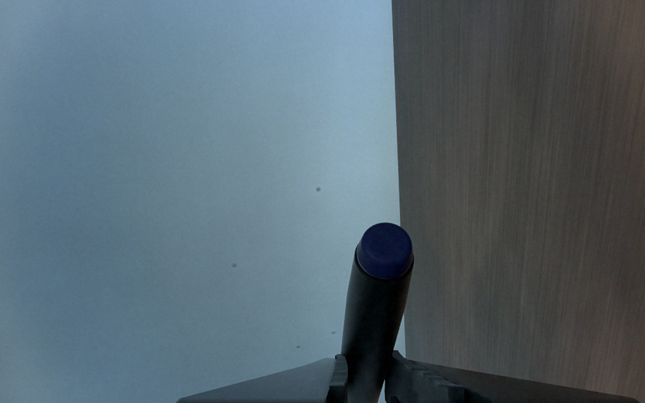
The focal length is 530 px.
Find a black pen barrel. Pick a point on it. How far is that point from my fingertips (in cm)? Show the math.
Where the fingertips would meet: pixel (364, 377), depth ≈ 14.7 cm
Black pen barrel: pixel (371, 320), depth ≈ 10.3 cm
Ahead = object depth - fingertip depth = 10.3 - 14.7 = -4.4 cm
Right of the fingertips ≈ -0.2 cm
Down from the fingertips ≈ -2.5 cm
Distance = √(ahead² + right² + down²) = √((-4.4)² + (-0.2)² + (-2.5)²) = 5.1 cm
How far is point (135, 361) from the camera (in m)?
0.559
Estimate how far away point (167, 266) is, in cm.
51.7
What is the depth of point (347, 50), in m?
0.457
